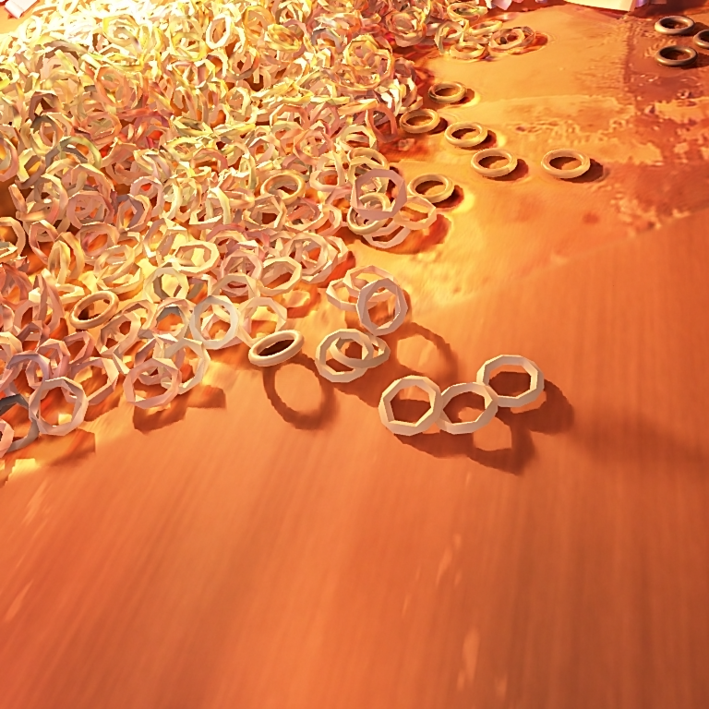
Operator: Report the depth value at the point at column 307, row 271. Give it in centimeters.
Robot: 34.1cm
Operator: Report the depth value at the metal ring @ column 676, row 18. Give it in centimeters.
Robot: 48.1cm
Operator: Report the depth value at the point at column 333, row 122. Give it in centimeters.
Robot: 42.9cm
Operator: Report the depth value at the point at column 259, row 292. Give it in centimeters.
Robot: 33.2cm
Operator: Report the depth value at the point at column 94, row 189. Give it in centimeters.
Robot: 39.4cm
